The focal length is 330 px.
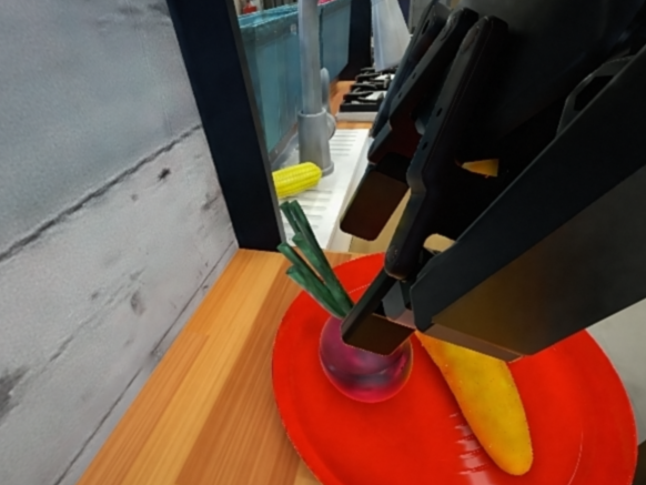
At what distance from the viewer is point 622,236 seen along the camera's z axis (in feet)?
0.17

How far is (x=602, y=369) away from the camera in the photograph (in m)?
0.18

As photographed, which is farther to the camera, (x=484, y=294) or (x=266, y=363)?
(x=266, y=363)

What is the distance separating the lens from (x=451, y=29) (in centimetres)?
10.5

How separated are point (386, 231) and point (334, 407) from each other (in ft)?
1.08

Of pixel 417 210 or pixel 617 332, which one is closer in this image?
pixel 417 210

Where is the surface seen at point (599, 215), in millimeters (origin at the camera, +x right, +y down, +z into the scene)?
(40, -4, 51)

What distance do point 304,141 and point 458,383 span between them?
12.47 inches

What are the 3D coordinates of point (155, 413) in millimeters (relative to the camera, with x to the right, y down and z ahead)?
(-102, 104, 187)

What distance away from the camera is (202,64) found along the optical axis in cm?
21.9

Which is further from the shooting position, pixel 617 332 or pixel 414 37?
pixel 617 332

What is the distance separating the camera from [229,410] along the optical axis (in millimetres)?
187

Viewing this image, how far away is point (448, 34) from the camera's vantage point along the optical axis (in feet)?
0.34

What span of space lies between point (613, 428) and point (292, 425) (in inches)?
6.02

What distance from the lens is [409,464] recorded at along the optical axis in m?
0.16

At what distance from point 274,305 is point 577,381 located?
193 mm

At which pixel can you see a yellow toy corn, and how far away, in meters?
(292, 185), 0.377 meters

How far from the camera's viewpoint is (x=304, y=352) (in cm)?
21.4
